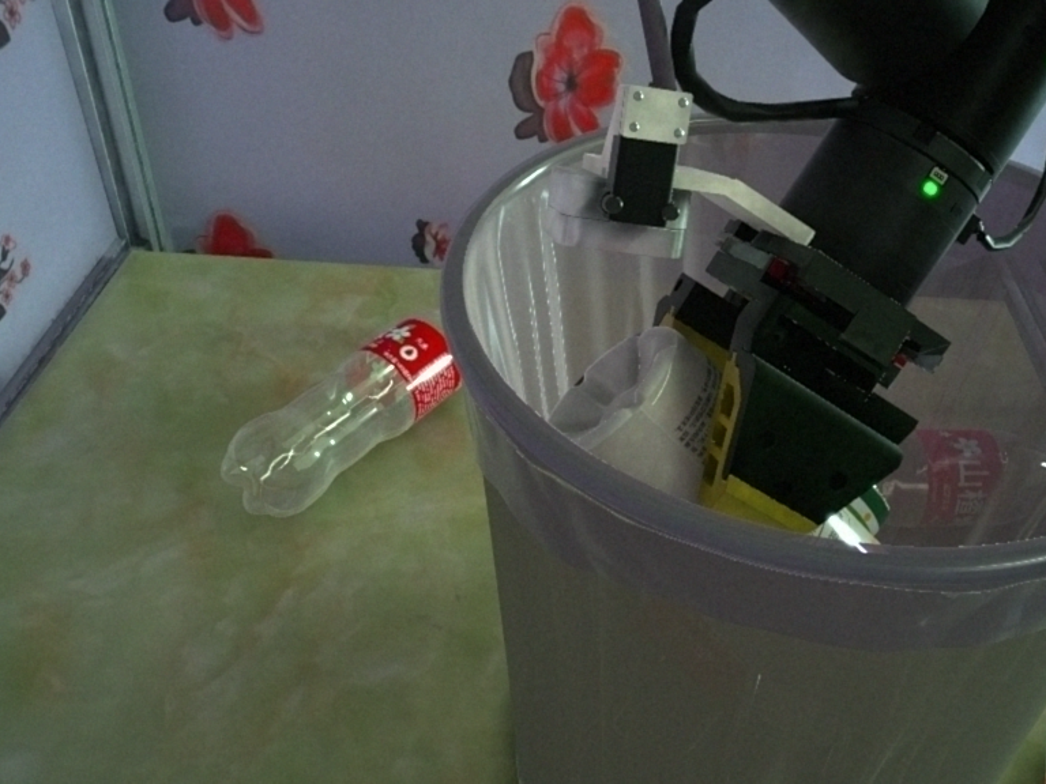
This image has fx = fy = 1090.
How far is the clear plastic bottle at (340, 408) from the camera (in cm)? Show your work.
Real size ≈ 5.1 cm
Edge pixels: (322, 381), (369, 450)
Size in pixels = sqrt((369 - 322)^2 + (450 - 381)^2) = 83 px
Depth = focal length * real size / size in pixels = 1090 * 5.1 / 83 = 67.0 cm
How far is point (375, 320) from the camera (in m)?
0.817
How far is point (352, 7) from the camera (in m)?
0.822
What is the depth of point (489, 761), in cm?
53.1
